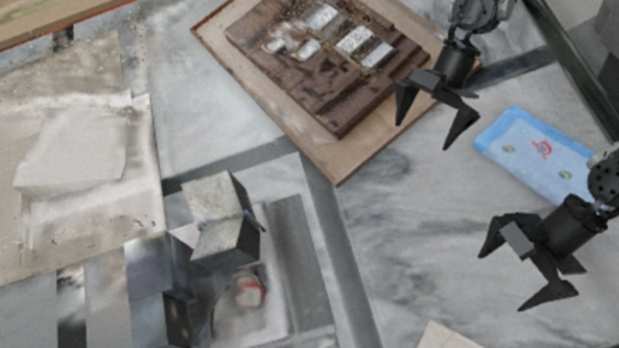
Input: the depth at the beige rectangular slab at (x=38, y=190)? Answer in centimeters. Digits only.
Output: 121
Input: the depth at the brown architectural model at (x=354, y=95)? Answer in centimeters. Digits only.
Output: 116
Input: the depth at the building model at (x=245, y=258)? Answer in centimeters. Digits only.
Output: 96
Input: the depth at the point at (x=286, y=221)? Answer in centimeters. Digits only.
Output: 111
